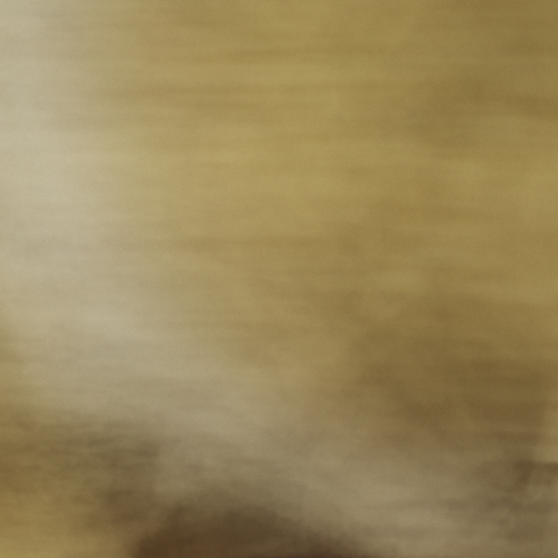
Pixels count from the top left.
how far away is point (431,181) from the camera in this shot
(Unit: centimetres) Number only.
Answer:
9.0
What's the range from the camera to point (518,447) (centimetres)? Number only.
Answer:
10.0
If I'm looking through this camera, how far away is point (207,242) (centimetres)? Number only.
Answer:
9.1
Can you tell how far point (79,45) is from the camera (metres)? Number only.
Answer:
0.085
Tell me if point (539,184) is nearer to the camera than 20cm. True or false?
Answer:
true
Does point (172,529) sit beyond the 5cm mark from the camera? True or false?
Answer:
true
